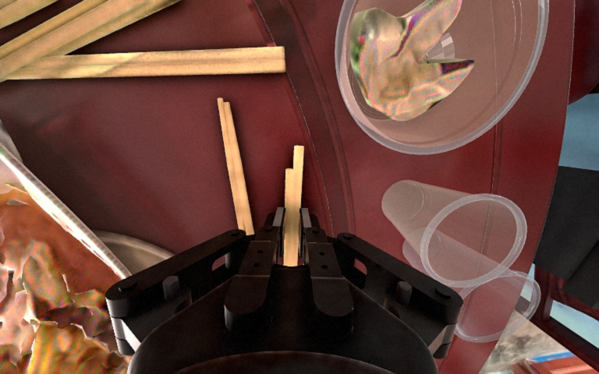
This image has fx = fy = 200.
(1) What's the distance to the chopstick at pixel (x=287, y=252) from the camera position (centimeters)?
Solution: About 16.4 cm.
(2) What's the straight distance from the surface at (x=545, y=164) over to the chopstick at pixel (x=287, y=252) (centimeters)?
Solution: About 28.0 cm.
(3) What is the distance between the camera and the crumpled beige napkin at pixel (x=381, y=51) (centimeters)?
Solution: About 12.1 cm.
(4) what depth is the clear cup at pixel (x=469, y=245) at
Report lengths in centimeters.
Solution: About 15.5 cm.
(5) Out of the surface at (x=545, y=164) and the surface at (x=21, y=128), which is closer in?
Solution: The surface at (x=21, y=128).
